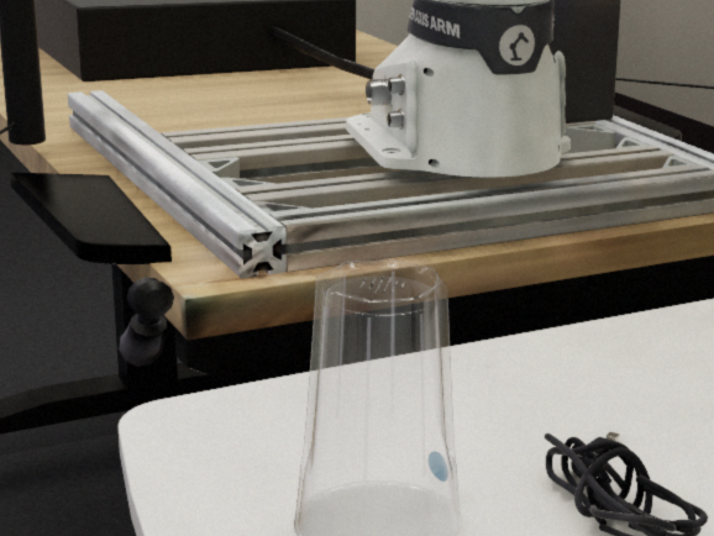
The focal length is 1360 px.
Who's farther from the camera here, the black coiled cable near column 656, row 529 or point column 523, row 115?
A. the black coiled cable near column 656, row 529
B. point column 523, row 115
B
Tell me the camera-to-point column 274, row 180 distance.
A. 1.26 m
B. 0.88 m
A
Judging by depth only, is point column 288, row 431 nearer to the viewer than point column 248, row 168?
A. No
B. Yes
B
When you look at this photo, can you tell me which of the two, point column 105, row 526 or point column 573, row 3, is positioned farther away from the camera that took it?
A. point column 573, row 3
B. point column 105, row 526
B
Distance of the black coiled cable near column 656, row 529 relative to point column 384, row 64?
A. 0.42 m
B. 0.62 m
B
